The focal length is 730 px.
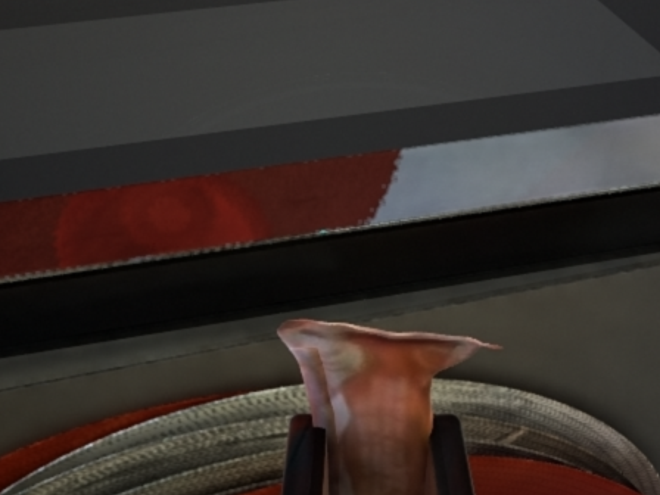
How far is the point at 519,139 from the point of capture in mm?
251

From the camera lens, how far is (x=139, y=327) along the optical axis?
0.23 m

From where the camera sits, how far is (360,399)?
0.414 feet

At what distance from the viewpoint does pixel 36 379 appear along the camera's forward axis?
23.8 cm

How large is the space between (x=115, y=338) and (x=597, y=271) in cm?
16.2

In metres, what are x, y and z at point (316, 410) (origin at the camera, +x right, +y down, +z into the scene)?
(-0.002, 0.029, 0.130)

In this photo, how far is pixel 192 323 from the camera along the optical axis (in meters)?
0.23

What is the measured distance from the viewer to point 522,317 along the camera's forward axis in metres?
0.25

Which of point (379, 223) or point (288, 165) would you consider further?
point (288, 165)

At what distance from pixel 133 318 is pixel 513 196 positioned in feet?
0.41

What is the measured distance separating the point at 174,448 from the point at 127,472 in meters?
0.02

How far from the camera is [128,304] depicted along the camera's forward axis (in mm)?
224

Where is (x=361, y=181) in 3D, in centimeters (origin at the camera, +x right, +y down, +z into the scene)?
(1.0, -2.1, 23.6)

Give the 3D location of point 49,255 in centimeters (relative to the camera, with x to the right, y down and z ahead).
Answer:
(-8.2, 0.2, 21.7)

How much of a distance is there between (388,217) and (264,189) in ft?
0.14

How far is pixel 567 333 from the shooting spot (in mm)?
261

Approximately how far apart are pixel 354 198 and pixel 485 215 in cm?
4.1

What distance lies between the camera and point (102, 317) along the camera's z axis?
0.739 feet

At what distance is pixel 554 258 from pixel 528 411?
0.232 ft
